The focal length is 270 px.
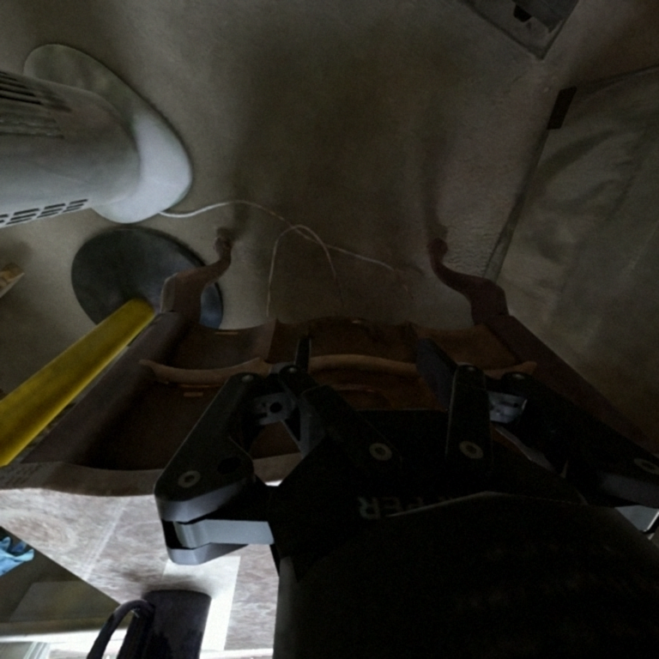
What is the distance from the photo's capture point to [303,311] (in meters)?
0.74

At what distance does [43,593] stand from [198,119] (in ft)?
3.72

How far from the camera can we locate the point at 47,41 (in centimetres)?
44.4

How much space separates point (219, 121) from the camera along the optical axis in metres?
0.51

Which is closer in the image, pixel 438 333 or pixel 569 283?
pixel 438 333

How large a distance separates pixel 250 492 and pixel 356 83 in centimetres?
64.0

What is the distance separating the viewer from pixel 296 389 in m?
0.11

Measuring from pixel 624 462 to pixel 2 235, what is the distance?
1.01m

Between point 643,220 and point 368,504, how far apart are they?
0.56 meters

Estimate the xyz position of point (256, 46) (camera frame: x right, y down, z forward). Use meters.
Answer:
(-0.122, -0.475, 0.456)

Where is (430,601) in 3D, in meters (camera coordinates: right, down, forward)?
(0.012, 0.032, 0.032)

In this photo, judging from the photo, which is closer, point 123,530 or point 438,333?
point 123,530

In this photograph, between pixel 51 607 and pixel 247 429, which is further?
pixel 51 607

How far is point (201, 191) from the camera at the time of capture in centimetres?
57.4

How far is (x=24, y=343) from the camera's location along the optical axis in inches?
30.45

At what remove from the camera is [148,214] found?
22.75 inches

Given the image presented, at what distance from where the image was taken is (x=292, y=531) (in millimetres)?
60

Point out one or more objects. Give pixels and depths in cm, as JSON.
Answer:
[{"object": "dark blue mug", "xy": [177, 633], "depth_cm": 27.7}, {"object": "tower fan", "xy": [79, 134], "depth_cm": 35.9}]
